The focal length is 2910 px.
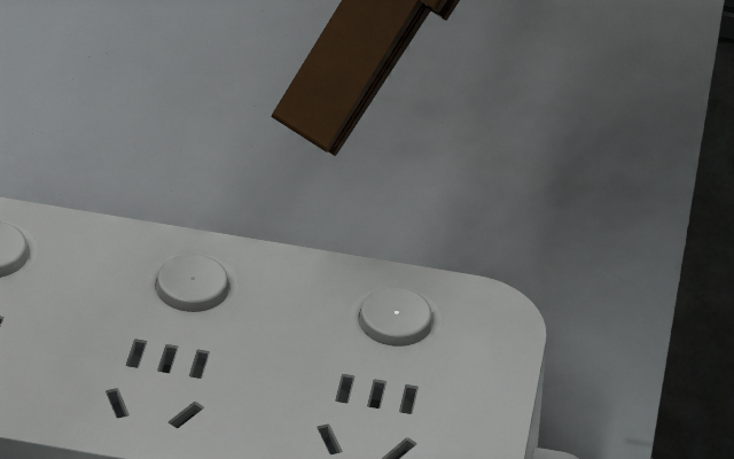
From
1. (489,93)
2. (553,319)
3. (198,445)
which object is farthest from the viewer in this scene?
(489,93)

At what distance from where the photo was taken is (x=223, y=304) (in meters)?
0.59

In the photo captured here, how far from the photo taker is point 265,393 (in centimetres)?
57.1

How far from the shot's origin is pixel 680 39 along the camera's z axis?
71.2cm

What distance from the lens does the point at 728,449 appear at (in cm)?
159.4

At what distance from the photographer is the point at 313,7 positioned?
0.71 metres

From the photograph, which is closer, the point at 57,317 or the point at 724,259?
the point at 57,317

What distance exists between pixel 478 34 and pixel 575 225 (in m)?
0.07

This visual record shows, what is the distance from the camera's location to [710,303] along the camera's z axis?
5.509 feet

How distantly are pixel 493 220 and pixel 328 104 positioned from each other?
0.09 m

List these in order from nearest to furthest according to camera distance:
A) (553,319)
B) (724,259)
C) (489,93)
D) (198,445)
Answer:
(198,445), (553,319), (489,93), (724,259)

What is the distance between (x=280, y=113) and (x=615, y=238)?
0.10 meters

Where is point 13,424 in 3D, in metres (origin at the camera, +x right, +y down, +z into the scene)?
(-0.068, 0.037, 0.560)

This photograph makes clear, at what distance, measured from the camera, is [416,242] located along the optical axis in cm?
65.3

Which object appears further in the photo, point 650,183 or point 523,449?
point 650,183

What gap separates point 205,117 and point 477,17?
7.8cm

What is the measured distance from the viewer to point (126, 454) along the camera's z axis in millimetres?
556

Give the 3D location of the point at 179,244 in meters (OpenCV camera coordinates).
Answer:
(-0.039, 0.003, 0.601)

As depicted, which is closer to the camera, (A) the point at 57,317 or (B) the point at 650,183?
(A) the point at 57,317

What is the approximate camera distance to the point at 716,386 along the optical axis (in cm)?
162.9

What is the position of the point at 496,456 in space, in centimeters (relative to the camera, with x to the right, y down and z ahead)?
(2.5, 4.4, 56.2)

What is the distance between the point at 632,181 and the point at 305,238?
0.08 meters

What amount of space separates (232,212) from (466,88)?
2.84 inches
